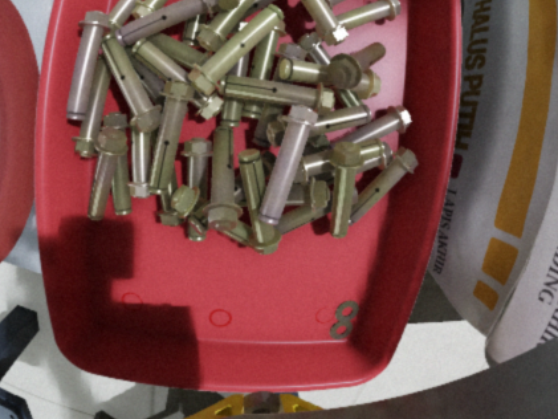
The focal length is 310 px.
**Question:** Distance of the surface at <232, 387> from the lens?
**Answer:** 0.181m

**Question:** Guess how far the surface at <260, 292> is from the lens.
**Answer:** 0.203m

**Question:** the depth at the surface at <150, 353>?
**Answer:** 0.185m

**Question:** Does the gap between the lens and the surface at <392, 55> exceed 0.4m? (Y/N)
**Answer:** N

